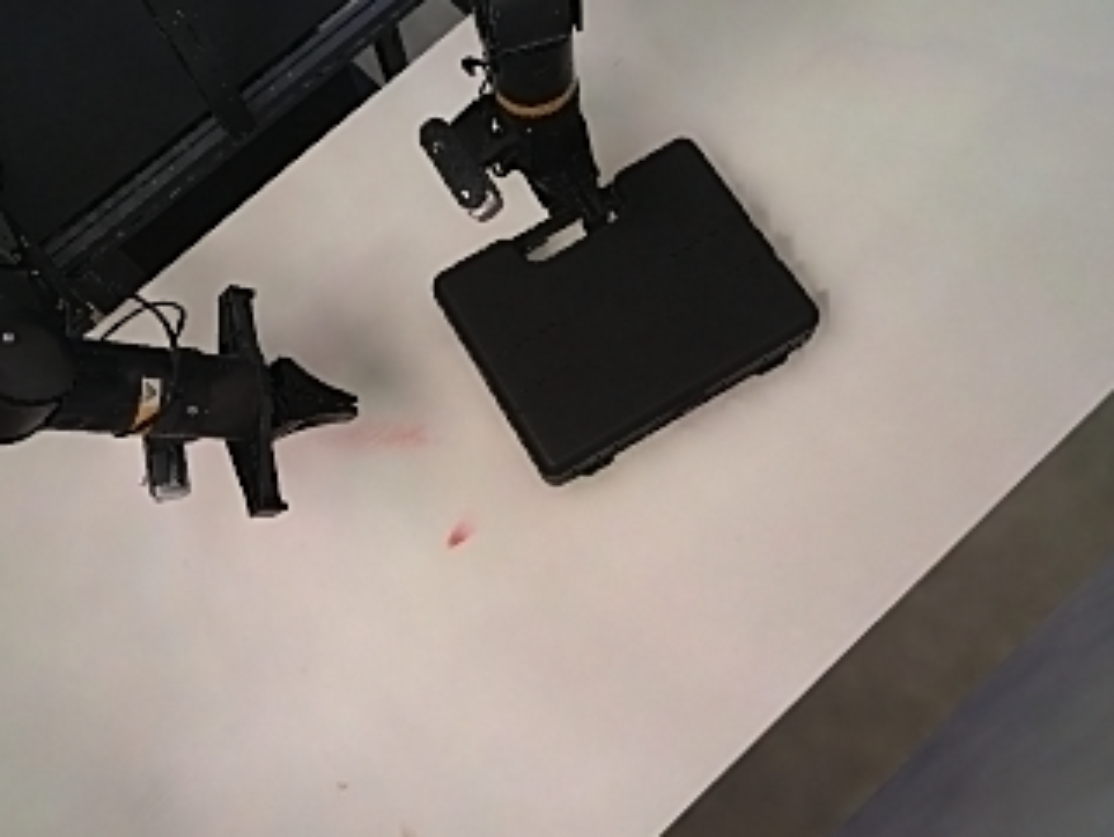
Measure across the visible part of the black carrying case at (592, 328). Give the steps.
Physical span ≈ 26.6 cm
Endpoints: (489, 389), (759, 231)
Span in pixels = sqrt((759 - 489)^2 + (389 - 231)^2) = 313 px
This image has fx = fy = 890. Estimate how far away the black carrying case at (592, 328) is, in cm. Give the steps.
Distance from the camera = focal length * physical span / span in pixels = 890 * 26.6 / 313 = 75.6 cm
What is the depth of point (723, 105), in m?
0.862
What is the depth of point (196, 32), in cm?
81.2
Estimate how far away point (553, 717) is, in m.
0.734
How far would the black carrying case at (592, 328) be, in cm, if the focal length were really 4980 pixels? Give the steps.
Distance from the camera = focal length * physical span / span in pixels = 4980 * 26.6 / 313 = 423.2 cm
